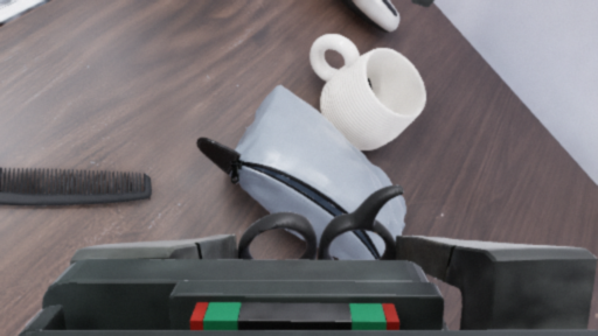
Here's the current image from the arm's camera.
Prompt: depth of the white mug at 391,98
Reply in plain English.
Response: Relative to the camera, the white mug at 391,98 sits at a depth of 54.7 cm.

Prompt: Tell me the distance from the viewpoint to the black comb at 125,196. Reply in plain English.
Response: The distance between the lens and the black comb at 125,196 is 38.9 cm.

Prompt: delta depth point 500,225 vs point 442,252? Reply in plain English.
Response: The additional distance from the camera to point 500,225, beyond point 442,252, is 48.3 cm.

